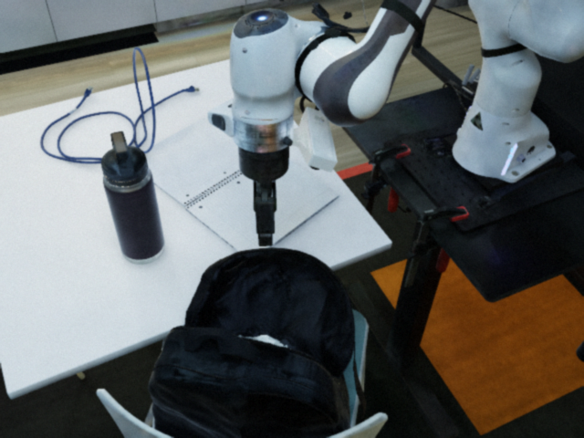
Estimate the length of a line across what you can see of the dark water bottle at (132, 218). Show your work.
Actual size ≈ 8.4 cm
Edges: (113, 222), (159, 213)
Size in pixels = √((159 - 113)² + (222 - 213)²) = 47 px
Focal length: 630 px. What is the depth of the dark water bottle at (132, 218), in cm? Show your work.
Depth = focal length × actual size / size in pixels = 630 × 8.4 / 47 = 112.6 cm
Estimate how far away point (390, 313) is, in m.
2.027
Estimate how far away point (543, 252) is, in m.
1.226
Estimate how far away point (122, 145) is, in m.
1.046
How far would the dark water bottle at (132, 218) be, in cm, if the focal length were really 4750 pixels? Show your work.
Depth = focal length × actual size / size in pixels = 4750 × 8.4 / 47 = 848.9 cm
